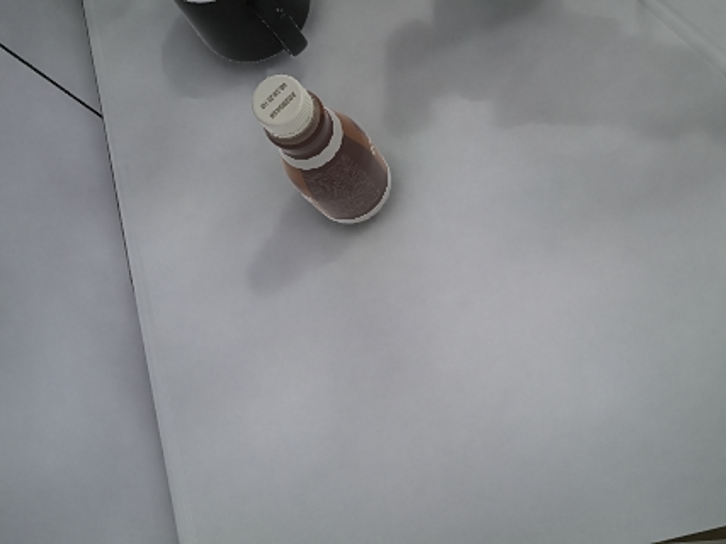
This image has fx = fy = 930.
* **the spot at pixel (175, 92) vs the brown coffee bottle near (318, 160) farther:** the spot at pixel (175, 92)
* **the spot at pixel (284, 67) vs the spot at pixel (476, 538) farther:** the spot at pixel (284, 67)
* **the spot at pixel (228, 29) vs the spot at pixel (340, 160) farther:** the spot at pixel (228, 29)
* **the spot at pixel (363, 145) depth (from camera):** 593 millimeters
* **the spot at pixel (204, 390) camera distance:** 674 millimeters
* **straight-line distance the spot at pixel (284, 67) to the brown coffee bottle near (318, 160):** 175 millimeters
